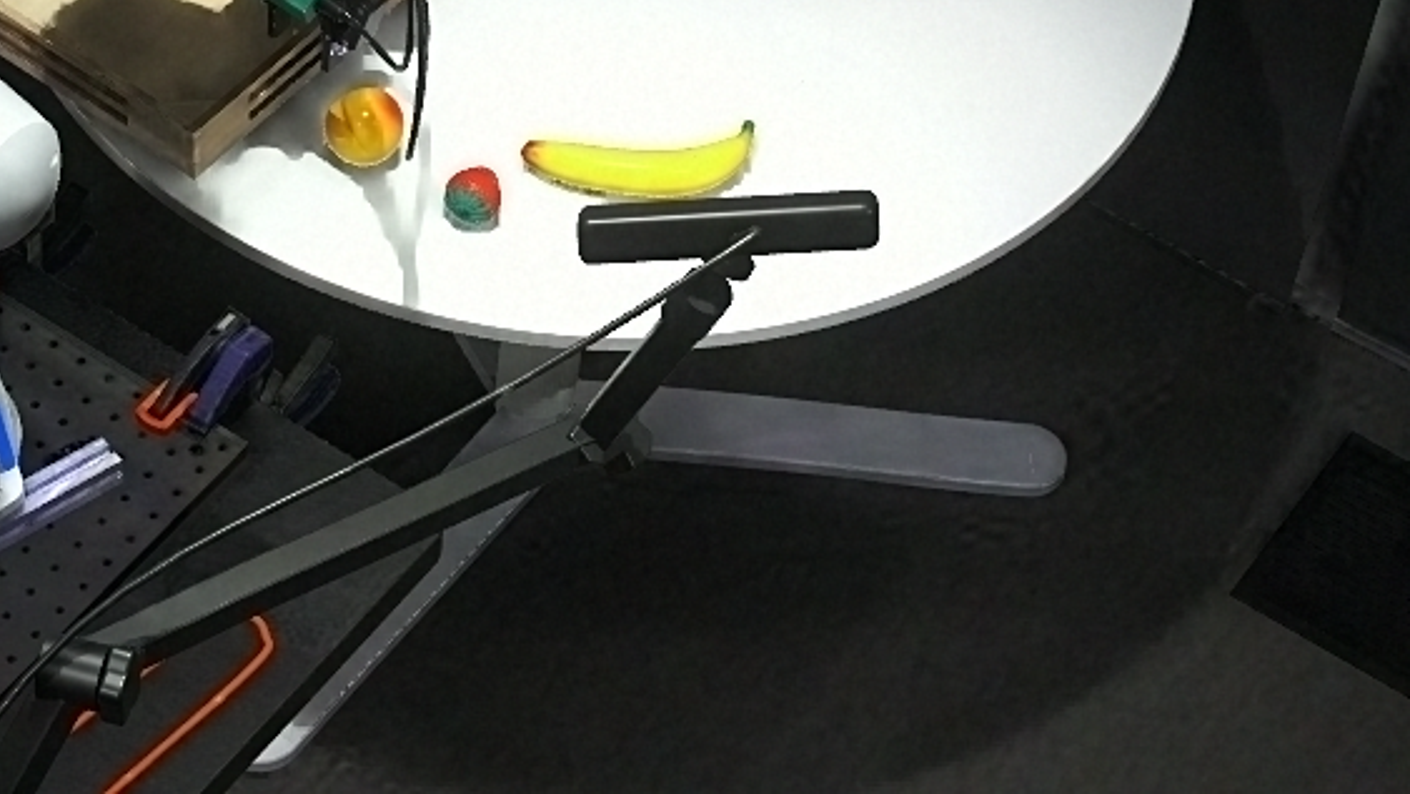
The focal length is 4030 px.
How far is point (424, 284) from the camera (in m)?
3.04
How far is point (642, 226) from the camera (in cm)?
229.0
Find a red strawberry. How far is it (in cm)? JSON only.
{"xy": [462, 194], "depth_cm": 305.4}
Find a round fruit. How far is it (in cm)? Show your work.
Position in the image: (351, 131)
Edges: (323, 126), (402, 126)
Size in pixels = 402 - 323 = 79 px
Physical size ≈ 6.1 cm
Distance from the camera = focal length * physical size / size in pixels = 4030 * 6.1 / 79 = 311.2 cm
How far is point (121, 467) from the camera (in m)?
2.78
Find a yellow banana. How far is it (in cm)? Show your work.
Position in the image: (617, 174)
Edges: (543, 174), (745, 155)
Size in pixels = sqrt((745 - 543)^2 + (174 - 155)^2) = 203 px
Physical size ≈ 15.7 cm
Distance from the camera = focal length * physical size / size in pixels = 4030 * 15.7 / 203 = 311.7 cm
